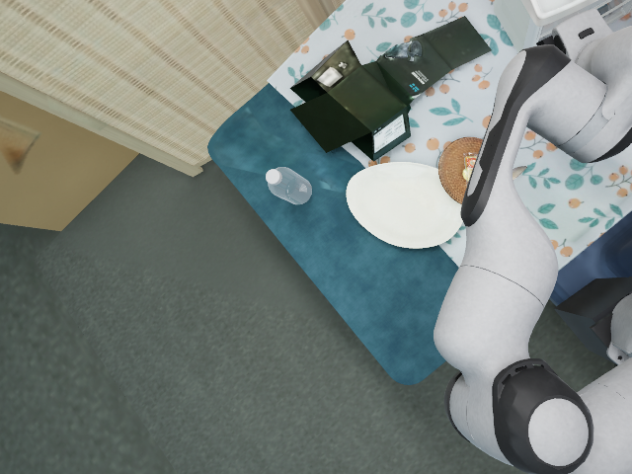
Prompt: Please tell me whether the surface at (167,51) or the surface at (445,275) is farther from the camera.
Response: the surface at (167,51)

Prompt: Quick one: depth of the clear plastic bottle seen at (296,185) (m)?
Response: 1.143 m

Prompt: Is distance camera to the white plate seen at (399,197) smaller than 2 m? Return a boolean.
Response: true

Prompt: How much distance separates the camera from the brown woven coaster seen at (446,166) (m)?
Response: 1.157 m

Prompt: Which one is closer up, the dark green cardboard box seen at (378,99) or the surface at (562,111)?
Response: the surface at (562,111)

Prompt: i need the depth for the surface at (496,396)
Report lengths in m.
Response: 0.594 m

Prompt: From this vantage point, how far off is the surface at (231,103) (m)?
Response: 1.754 m

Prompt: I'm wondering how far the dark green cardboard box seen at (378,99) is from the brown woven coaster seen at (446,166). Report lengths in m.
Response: 0.200 m

